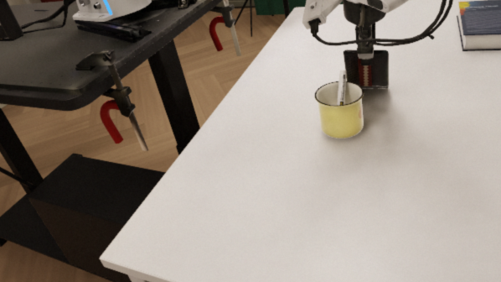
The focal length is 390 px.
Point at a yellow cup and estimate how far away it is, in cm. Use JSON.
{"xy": [343, 122], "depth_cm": 77.8}
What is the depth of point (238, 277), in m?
0.585
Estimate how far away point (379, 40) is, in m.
0.626
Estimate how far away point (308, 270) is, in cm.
56.9
